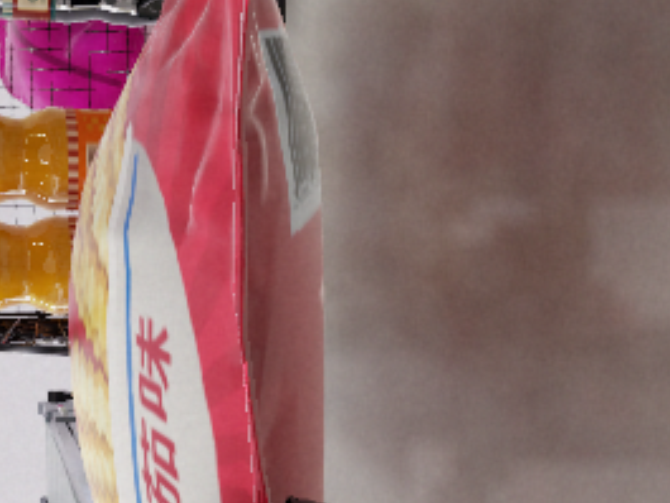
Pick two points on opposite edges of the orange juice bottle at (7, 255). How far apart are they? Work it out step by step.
Actual span ≈ 5.1 cm
Opposite edges: (7, 223), (7, 308)
Apparent span = 308 - 223 = 85 px
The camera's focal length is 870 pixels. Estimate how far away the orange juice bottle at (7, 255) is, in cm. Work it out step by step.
Depth = focal length × actual span / apparent span = 870 × 5.1 / 85 = 52.2 cm
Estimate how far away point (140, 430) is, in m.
0.130
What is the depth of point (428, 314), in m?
0.228
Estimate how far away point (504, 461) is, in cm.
19.5
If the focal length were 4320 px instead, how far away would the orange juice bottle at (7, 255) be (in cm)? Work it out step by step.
Depth = focal length × actual span / apparent span = 4320 × 5.1 / 85 = 259.2 cm
